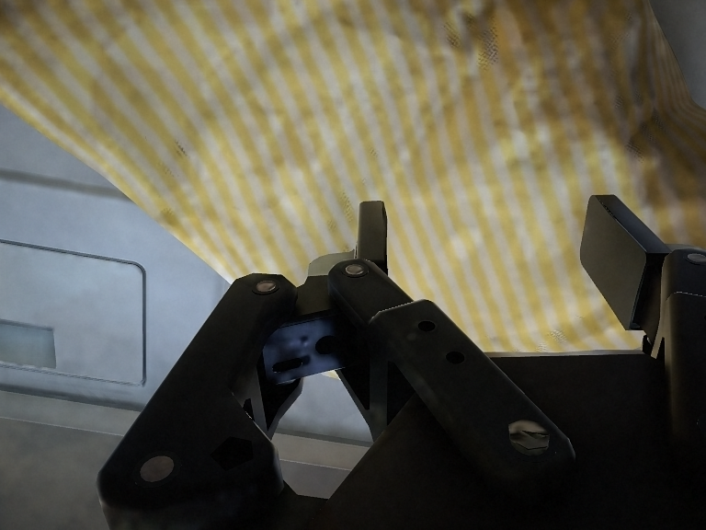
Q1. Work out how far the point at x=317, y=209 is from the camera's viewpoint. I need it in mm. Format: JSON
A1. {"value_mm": 213}

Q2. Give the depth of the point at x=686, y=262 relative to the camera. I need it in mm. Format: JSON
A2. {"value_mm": 119}

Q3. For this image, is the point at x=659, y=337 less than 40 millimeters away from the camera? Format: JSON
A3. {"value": false}

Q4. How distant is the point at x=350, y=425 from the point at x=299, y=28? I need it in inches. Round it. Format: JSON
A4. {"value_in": 10}

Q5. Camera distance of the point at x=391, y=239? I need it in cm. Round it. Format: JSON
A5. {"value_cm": 22}

